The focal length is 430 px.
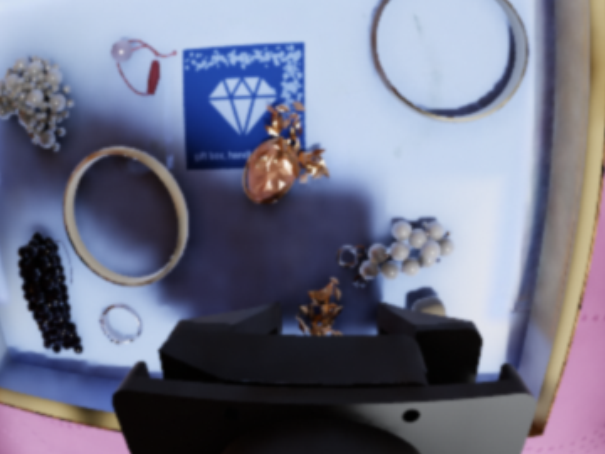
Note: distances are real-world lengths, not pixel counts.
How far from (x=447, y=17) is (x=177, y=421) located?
0.170 m

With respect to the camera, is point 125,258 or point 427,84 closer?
point 427,84

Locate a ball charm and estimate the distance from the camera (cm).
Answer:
(123, 52), 15.9 cm

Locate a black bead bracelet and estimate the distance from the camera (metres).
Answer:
(42, 290), 0.193 metres

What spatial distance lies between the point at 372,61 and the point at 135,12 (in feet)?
0.348

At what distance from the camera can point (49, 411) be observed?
18.6cm

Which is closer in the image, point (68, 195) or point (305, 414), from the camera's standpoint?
point (305, 414)

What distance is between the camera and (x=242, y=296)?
0.641 ft

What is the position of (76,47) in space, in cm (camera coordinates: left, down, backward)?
(10.7, -8.2, -16.8)

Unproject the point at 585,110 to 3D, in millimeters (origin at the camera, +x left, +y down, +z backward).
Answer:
(-107, -45, -133)

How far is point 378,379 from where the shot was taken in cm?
9.3

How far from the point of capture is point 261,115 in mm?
171

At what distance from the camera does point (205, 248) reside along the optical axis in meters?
0.190

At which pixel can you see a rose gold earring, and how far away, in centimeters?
(323, 301), 18.4 centimeters

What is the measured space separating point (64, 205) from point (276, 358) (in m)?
0.138

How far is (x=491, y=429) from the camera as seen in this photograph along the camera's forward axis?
86mm

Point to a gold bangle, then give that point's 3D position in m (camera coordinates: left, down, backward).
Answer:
[78,248], at (0.110, 0.010, -0.189)

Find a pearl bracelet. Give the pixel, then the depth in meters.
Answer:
[437, 229], 0.170 meters

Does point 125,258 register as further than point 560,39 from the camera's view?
Yes

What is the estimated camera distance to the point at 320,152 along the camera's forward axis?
6.58 inches

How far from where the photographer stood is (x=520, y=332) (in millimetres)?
190
